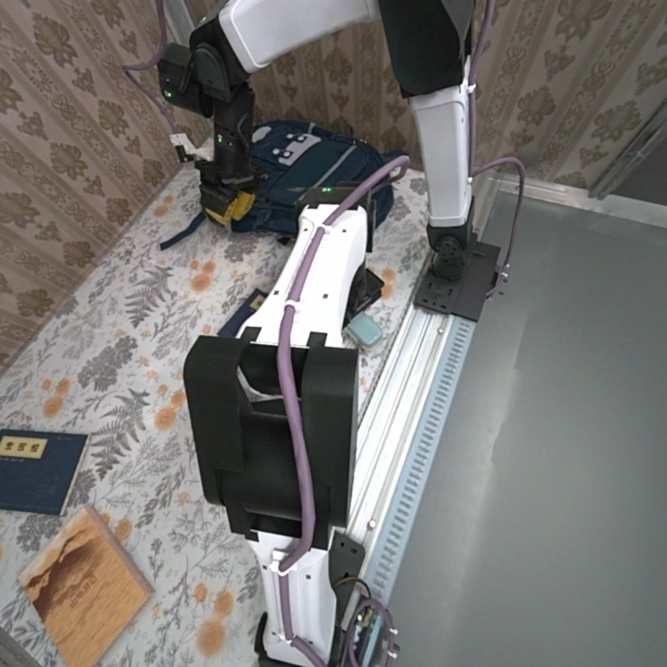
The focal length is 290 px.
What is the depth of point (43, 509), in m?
0.498
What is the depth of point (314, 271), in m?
0.205
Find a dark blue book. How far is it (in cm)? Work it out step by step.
Pixel: (44, 469)
Endpoints: (40, 513), (46, 432)
Size in the image = sqrt((46 - 40)^2 + (513 - 432)^2) = 81 px
Physical size ≈ 13.7 cm
Distance from the camera = focal length * physical size / size in the image = 290 * 13.7 / 81 = 49.0 cm
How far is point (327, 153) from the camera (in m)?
0.684
